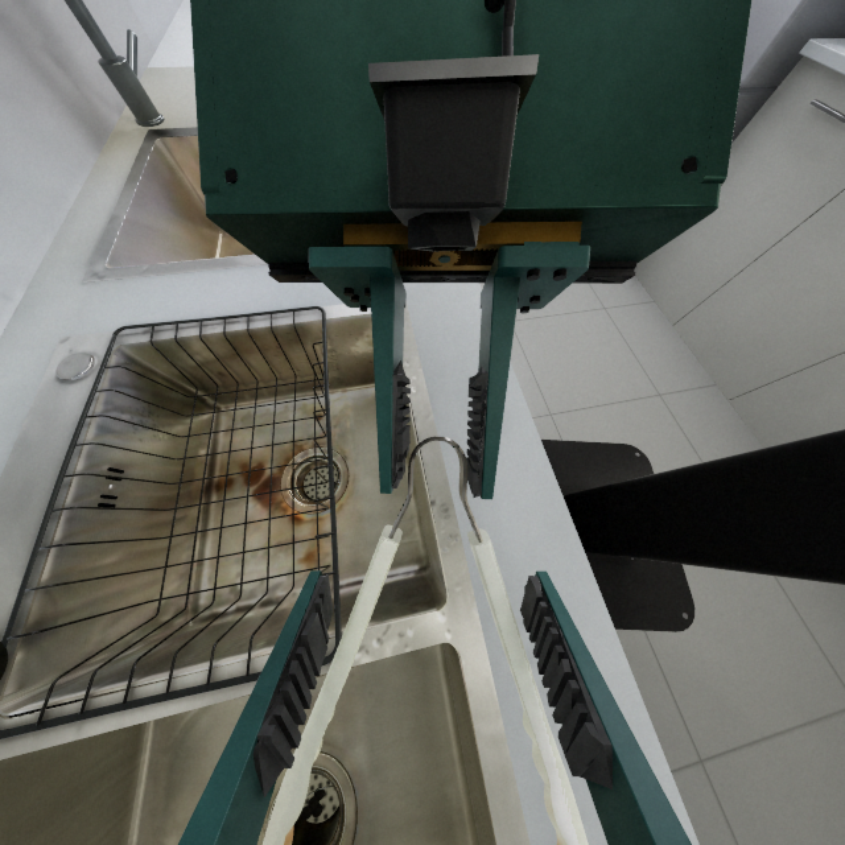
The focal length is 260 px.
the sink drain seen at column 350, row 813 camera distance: 288 mm
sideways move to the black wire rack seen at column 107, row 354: 368 mm left
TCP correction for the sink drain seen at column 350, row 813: 84 mm left, 413 mm down
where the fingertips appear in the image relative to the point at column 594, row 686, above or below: above
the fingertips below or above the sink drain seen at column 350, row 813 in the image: above
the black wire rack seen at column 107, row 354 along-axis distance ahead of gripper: 235 mm
